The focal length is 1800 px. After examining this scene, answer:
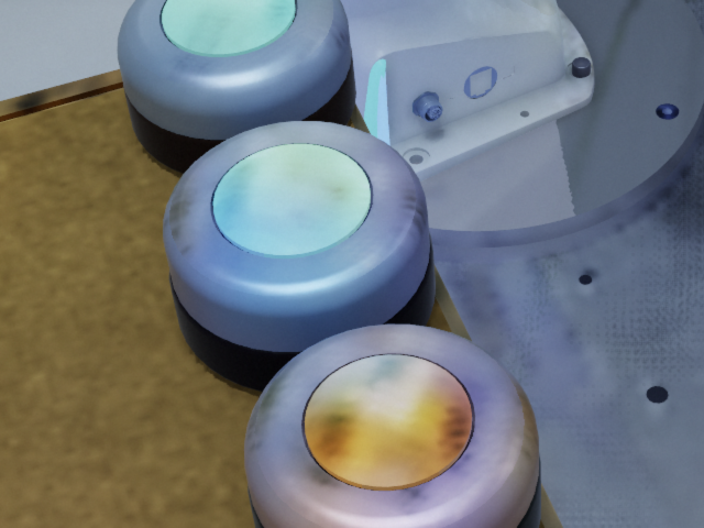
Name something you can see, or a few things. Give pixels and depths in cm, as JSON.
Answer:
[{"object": "blue light button", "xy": [274, 303], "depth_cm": 45.8}]

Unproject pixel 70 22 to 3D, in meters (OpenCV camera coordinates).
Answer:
(-0.120, -0.103, 0.769)

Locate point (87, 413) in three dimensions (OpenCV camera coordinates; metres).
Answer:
(-0.072, 0.040, 0.487)

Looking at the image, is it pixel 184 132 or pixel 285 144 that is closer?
pixel 285 144

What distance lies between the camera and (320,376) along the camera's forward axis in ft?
1.446

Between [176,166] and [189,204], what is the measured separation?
6.2 centimetres

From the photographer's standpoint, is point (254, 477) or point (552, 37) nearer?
point (254, 477)

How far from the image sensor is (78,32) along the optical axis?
76.4 centimetres

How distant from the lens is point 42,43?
76.1 centimetres

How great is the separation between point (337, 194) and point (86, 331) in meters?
0.086

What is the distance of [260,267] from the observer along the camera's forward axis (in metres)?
0.463

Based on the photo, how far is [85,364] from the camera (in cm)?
49.9

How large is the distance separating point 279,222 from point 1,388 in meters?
0.093

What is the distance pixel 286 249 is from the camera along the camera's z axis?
18.32 inches

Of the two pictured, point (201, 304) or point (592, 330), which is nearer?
point (201, 304)

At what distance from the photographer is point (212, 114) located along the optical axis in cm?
52.0

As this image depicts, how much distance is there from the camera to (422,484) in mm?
416

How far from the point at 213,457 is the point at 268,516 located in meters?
0.054
